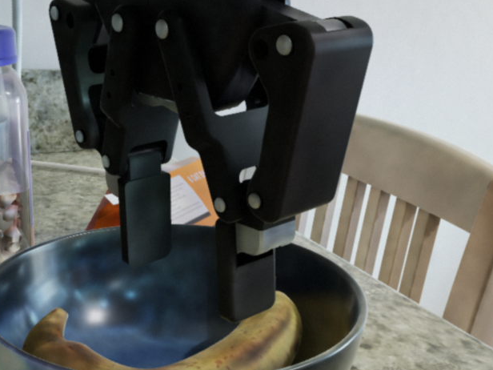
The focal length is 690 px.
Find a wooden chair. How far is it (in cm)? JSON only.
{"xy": [489, 223], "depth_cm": 57.0}
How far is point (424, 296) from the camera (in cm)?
127.9
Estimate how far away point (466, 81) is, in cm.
116.3
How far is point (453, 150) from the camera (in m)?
0.647
